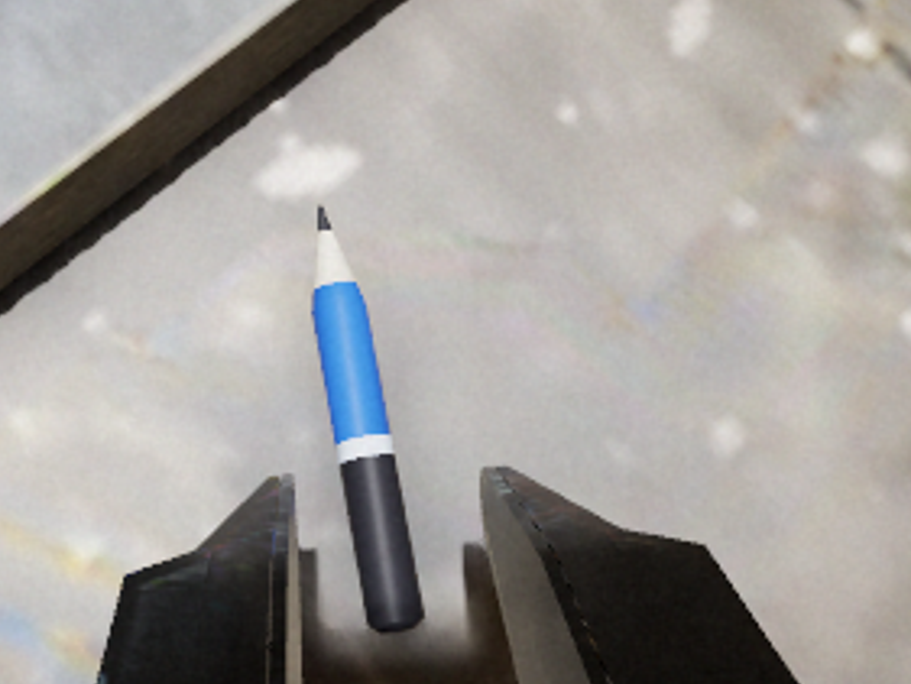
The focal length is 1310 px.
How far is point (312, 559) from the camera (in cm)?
17.2
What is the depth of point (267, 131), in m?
0.187
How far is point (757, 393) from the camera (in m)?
0.183
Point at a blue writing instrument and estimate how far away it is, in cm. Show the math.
Location: (338, 319)
Edges: (318, 204), (398, 631)
Size in the image = √((398 - 318)² + (631 - 204)²) = 434 px
Real size ≈ 5.8 cm
Distance from the camera = focal length · real size / size in the image = 1310 · 5.8 / 434 = 17.5 cm
